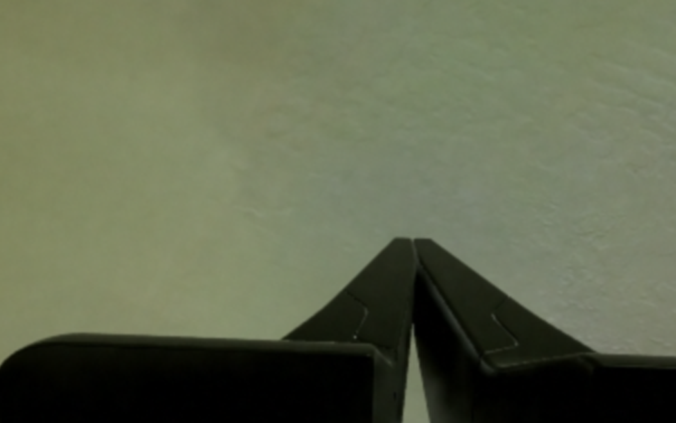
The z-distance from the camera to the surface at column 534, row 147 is 11 in.
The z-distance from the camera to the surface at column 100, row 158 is 12 in.
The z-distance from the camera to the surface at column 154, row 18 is 12 in.
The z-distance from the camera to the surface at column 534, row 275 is 11 in.
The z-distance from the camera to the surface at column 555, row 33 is 10 in.
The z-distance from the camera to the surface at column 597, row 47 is 10 in.
